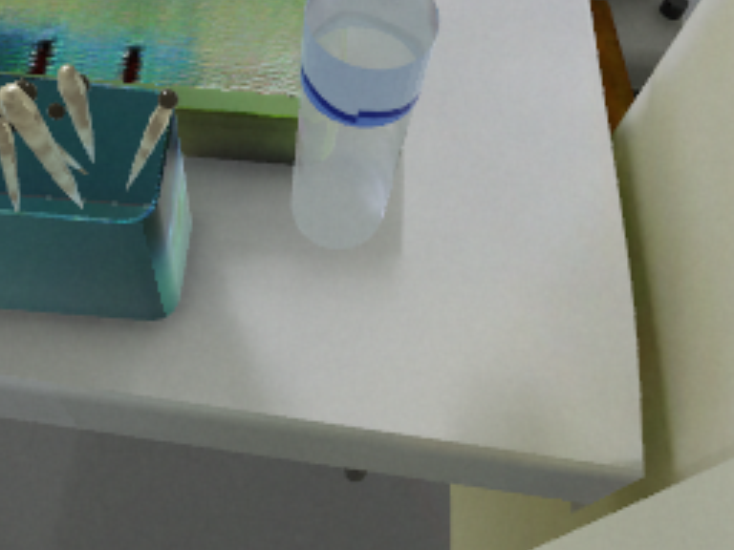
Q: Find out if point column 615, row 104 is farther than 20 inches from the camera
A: yep
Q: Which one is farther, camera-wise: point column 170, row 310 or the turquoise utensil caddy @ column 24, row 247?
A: point column 170, row 310
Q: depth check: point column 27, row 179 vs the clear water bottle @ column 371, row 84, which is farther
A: point column 27, row 179
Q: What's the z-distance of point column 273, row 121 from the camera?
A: about 19.9 inches
